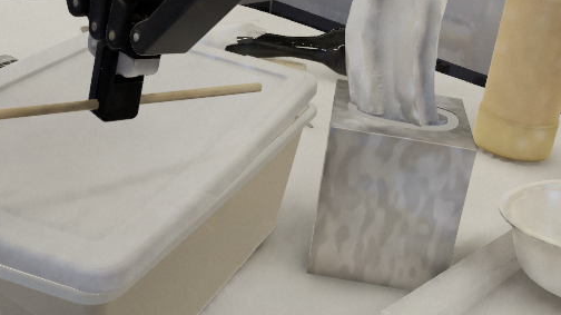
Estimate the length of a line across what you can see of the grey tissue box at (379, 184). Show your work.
True size ≈ 11.0 cm
Endpoints: (321, 175), (465, 199)
Apparent size = sqrt((465 - 321)^2 + (199 - 175)^2) = 146 px
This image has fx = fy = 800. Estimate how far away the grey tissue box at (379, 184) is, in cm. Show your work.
Depth = focal length * true size / apparent size = 800 * 11.0 / 146 = 60.3 cm
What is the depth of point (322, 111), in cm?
97.3
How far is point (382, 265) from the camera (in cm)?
63.2
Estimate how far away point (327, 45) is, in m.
1.189
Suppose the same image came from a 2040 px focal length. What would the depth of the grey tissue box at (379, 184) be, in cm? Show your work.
Depth = focal length * true size / apparent size = 2040 * 11.0 / 146 = 153.7 cm
